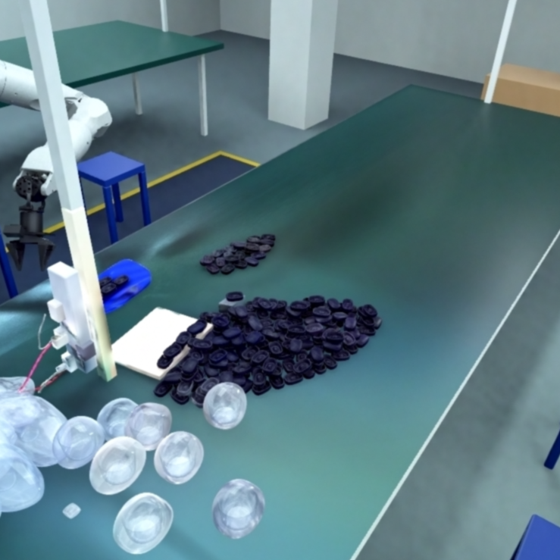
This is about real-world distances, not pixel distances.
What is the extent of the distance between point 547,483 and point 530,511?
0.525ft

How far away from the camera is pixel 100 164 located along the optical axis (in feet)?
10.436

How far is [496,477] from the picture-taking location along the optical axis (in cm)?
212.6

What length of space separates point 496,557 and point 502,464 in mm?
391

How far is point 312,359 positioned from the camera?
145.9 cm

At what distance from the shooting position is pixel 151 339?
1526mm

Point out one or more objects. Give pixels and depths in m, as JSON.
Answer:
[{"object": "translucent rounded container", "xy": [239, 510], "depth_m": 1.052}, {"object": "power strip", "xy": [66, 276], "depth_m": 1.166}]

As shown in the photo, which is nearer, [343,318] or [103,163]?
[343,318]

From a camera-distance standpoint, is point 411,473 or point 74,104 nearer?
point 74,104

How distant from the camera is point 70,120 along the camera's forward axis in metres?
1.724

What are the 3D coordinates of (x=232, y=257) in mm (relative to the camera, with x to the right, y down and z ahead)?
(-157, -75, 1866)

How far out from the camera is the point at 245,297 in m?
1.673

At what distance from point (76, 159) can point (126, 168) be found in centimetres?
152.3

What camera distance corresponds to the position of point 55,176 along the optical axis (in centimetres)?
111.3

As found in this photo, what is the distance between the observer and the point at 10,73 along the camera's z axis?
162.3 centimetres

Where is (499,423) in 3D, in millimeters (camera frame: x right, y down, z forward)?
(909, 593, 2342)

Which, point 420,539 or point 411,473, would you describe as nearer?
point 420,539

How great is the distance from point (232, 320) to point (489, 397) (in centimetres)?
140.1
